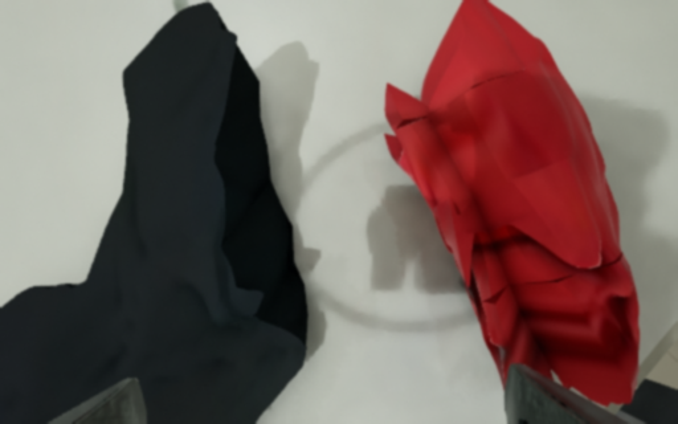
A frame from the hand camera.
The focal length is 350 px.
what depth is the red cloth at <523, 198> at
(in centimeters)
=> Close to 19.5 centimeters.
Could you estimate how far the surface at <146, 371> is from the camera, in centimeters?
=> Looks like 22.1 centimeters.
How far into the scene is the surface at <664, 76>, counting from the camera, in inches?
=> Around 12.2 inches.
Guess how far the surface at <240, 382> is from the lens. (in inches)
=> Close to 9.3 inches.
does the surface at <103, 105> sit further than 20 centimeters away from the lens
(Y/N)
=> Y
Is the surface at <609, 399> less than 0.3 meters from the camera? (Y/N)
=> Y
